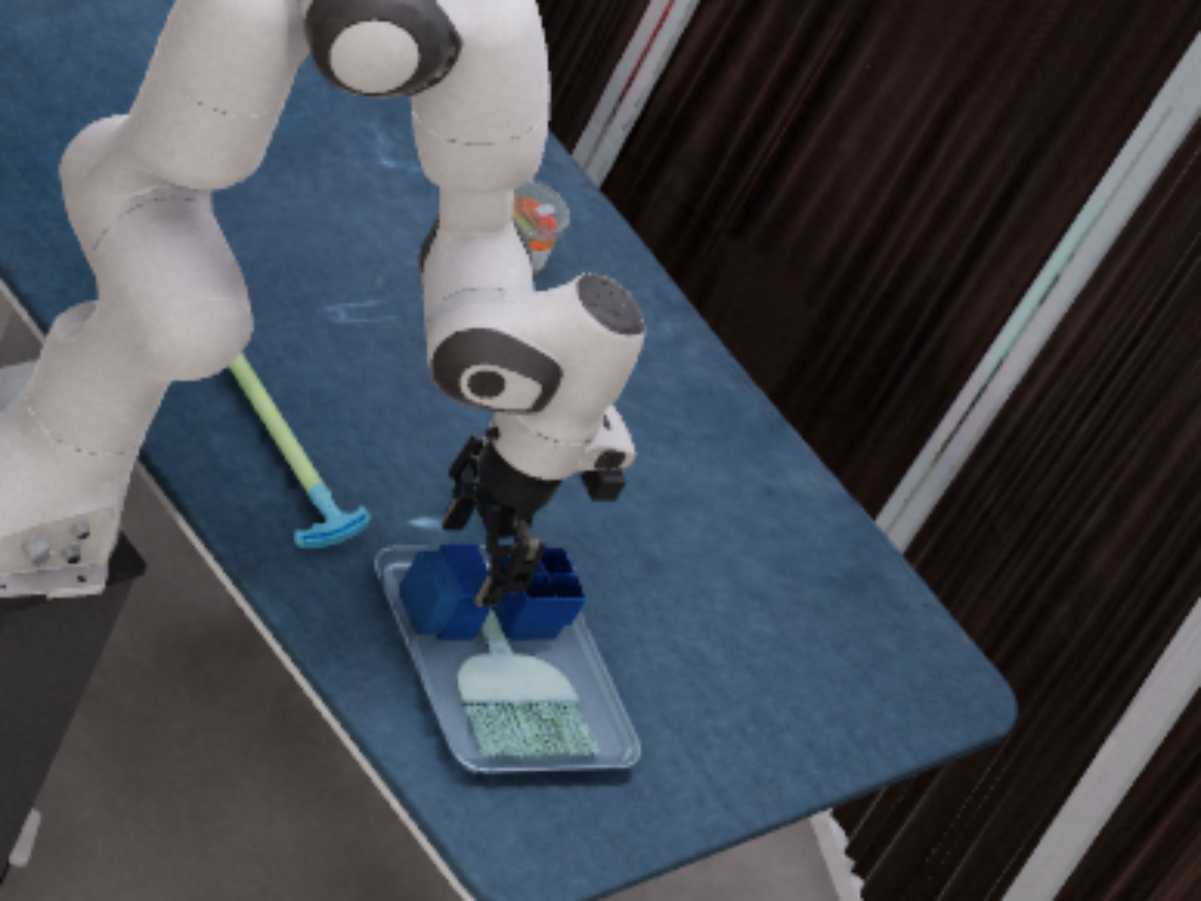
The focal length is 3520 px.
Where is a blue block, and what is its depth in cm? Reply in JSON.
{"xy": [431, 574], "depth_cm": 321.3}
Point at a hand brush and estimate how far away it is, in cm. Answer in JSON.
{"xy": [493, 679], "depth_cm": 323.5}
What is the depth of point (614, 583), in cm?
339.6
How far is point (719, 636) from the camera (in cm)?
340.4
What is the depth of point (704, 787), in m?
3.26
